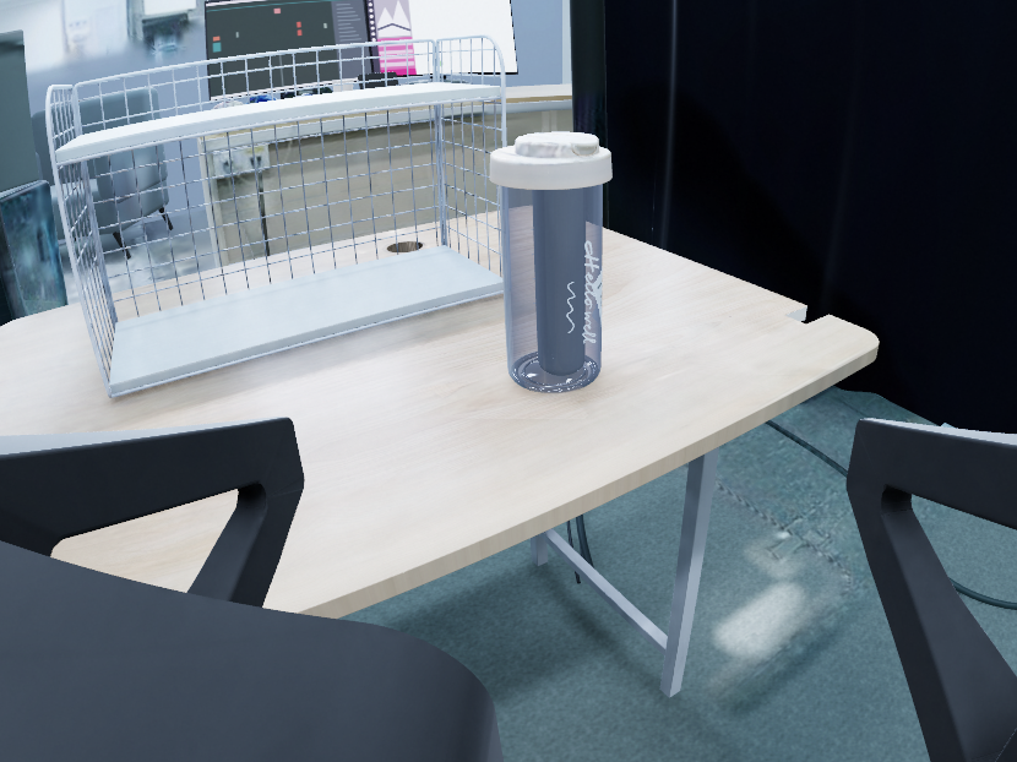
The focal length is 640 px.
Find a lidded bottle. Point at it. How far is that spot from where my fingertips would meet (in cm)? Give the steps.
Where the fingertips would meet: at (571, 460), depth ≈ 10.7 cm
Lidded bottle: at (549, 261), depth ≈ 41.9 cm
Ahead = object depth - fingertip depth = 41.9 - 10.7 = 31.2 cm
Right of the fingertips ≈ -2.4 cm
Down from the fingertips ≈ -5.4 cm
Straight-line distance = √(ahead² + right² + down²) = √(31.2² + (-2.4)² + (-5.4)²) = 31.8 cm
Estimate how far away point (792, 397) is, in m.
0.466
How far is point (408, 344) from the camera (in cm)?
53.5
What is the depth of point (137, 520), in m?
0.306
